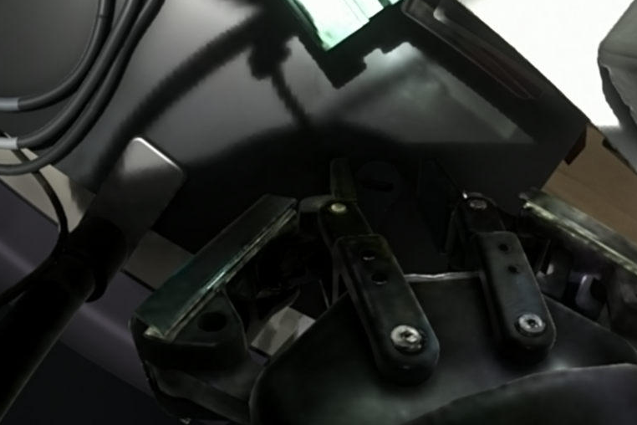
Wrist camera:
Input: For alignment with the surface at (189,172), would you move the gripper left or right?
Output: left
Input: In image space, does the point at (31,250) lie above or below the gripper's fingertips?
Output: below
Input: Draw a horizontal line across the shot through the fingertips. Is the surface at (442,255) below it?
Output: yes
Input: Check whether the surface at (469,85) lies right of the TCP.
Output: yes
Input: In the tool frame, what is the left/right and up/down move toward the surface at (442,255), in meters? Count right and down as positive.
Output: 0.034, 0.044
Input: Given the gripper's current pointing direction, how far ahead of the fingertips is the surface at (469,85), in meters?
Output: 0.017
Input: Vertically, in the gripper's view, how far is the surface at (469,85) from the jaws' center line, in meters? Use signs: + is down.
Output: -0.035
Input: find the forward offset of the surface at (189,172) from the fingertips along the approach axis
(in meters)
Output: 0.012
